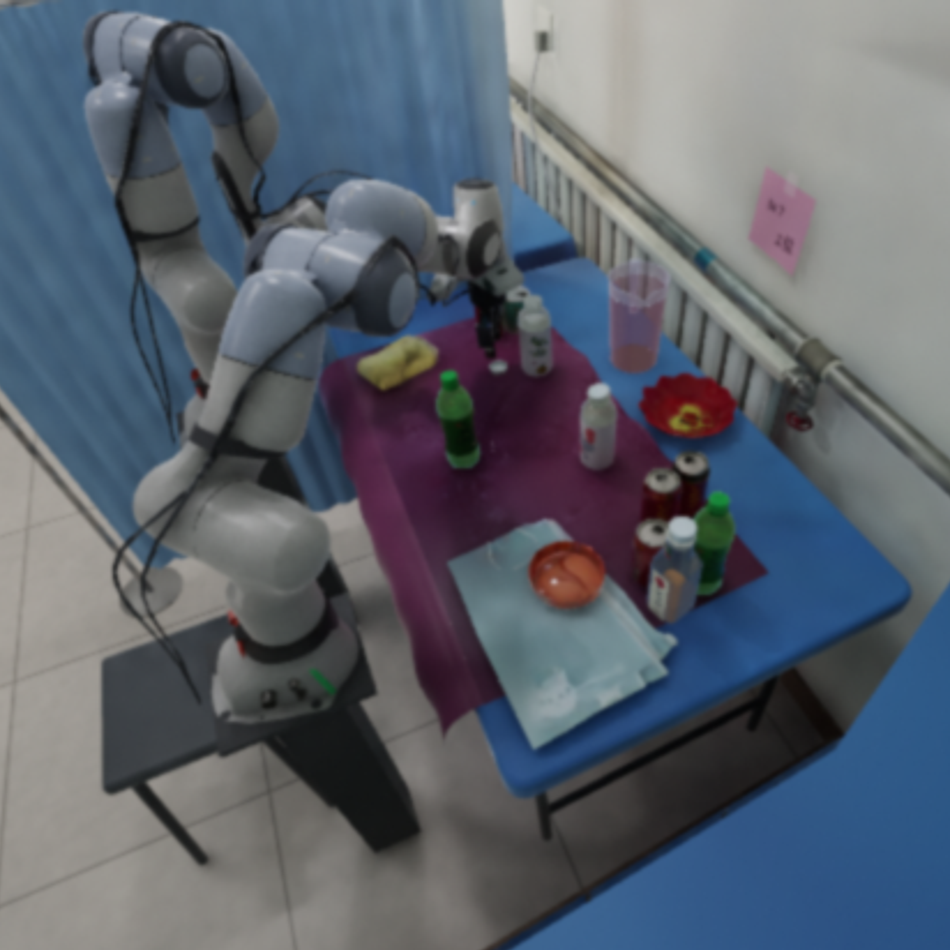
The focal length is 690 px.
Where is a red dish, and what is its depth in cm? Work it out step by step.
Location: (706, 409)
Edges: (641, 399), (732, 412)
Apparent span = √((732 - 641)² + (412 - 399)²) = 92 px
Real span ≈ 18.5 cm
Depth = focal length × real span / apparent span = 690 × 18.5 / 92 = 138.8 cm
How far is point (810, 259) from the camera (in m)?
1.21
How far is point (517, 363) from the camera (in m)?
1.55
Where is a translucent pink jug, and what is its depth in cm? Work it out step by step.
Location: (630, 280)
Edges: (639, 261), (639, 372)
Apparent span = 372 - 261 = 111 px
Real span ≈ 23.0 cm
Depth = focal length × real span / apparent span = 690 × 23.0 / 111 = 143.0 cm
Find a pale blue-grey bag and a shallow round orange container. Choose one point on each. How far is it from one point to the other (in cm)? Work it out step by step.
Pale blue-grey bag: at (607, 632), depth ≈ 107.1 cm
Shallow round orange container: at (554, 572), depth ≈ 113.2 cm
Difference in the image plane ≈ 11.9 cm
Depth difference = 113.2 - 107.1 = 6.1 cm
Total distance = √(difference in the image plane² + depth difference²) = √(11.9² + 6.1²) = 13.4 cm
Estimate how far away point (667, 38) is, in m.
1.38
